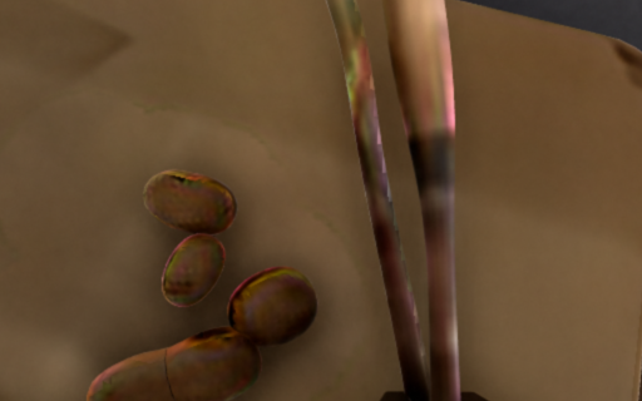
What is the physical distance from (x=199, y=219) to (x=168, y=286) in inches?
0.58

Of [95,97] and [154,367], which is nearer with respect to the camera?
[154,367]

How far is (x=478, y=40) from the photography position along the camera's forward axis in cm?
13.4

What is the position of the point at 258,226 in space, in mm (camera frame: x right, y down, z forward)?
(-14, 6, 114)

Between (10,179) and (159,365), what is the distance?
2.61 inches

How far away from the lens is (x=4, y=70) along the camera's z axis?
13.6 centimetres

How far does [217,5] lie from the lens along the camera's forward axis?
14.2 centimetres

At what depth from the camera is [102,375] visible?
3.59 inches

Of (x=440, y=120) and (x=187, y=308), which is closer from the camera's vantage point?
(x=440, y=120)

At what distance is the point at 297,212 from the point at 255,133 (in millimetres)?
25

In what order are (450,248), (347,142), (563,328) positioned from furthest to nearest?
(347,142), (563,328), (450,248)

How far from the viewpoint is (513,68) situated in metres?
0.13

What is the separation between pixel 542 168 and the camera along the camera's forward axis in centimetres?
11.7

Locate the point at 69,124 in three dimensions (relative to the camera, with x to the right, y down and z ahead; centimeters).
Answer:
(-6.4, -1.9, 12.8)

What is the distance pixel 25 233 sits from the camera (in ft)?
0.38

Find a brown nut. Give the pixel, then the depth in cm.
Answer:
(282, 317), 9.1 cm

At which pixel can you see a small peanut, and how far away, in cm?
(178,285), 9.9 cm

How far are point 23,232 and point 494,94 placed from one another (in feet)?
0.40

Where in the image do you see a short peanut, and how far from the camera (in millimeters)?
(212, 203), 102 millimeters

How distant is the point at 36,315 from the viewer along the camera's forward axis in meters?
0.11
